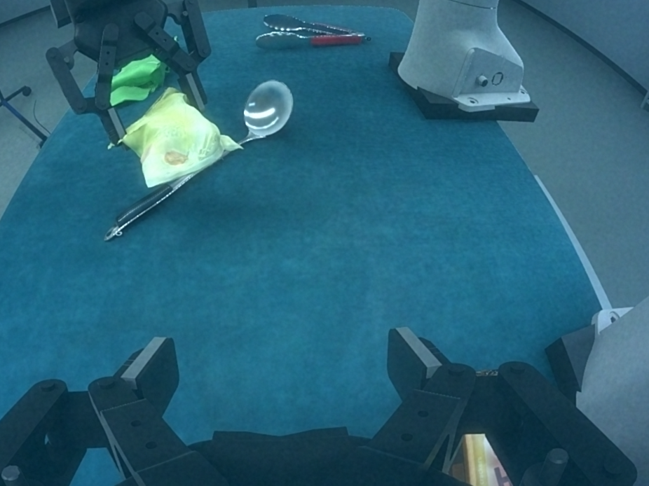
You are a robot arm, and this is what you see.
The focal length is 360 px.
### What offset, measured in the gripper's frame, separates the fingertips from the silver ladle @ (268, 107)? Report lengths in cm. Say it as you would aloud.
Left two centimetres, up seventeen centimetres, forward thirty-two centimetres.

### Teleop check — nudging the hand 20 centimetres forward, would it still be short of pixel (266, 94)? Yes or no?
Yes.

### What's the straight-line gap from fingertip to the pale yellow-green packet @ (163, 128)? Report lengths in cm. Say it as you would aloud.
Eighteen centimetres.

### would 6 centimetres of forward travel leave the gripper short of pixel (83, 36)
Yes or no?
Yes.

